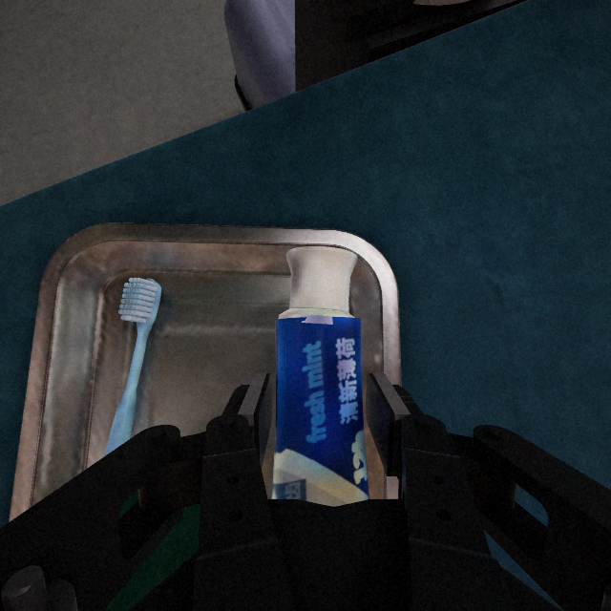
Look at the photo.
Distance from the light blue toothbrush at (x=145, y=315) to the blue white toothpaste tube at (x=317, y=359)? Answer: 102 mm.
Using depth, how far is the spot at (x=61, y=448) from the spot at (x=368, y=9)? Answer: 305 mm.
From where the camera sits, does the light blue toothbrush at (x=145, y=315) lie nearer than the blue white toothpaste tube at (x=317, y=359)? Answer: No.
